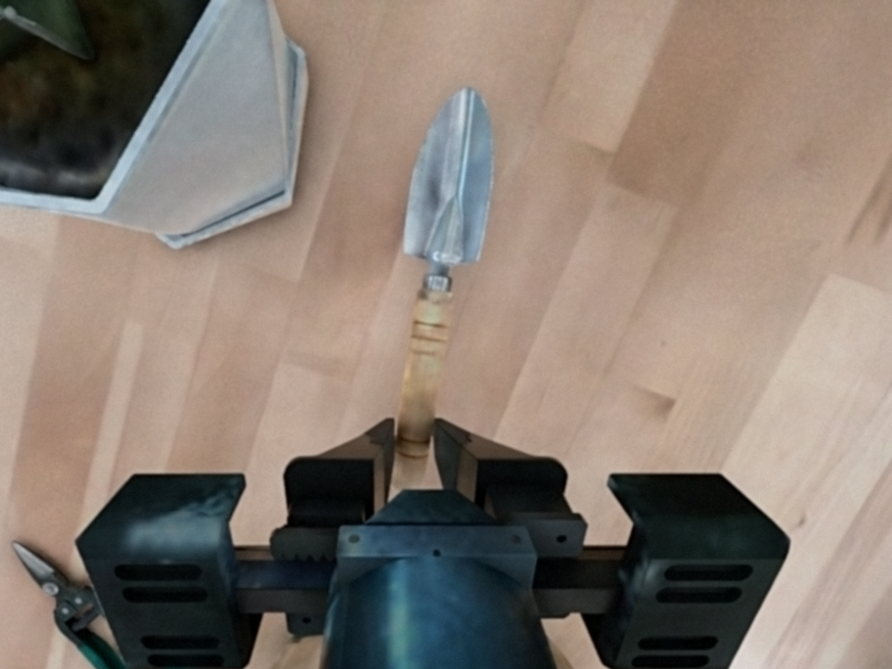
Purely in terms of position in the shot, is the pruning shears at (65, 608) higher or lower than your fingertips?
lower
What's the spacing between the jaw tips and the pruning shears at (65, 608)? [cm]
27.6
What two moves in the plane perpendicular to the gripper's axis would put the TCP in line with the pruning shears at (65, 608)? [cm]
left: 22.9, down: 15.4
